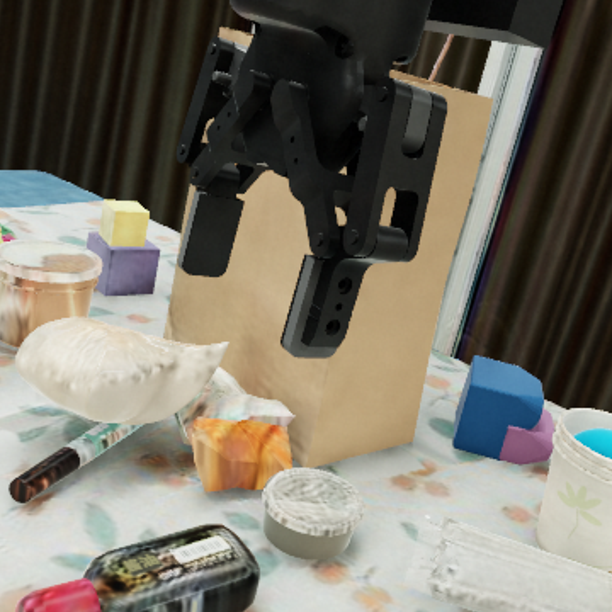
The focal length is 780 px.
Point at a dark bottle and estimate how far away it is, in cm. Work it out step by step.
Pixel: (179, 565)
Edges: (100, 607), (258, 563)
Apparent span = sqrt((258 - 100)**2 + (607 - 563)**2) = 164 px
Real span ~ 7.5 cm
Depth = focal length * real span / apparent span = 780 * 7.5 / 164 = 35.7 cm
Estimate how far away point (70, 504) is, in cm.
43.2
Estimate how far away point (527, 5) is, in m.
0.303
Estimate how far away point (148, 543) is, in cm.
37.4
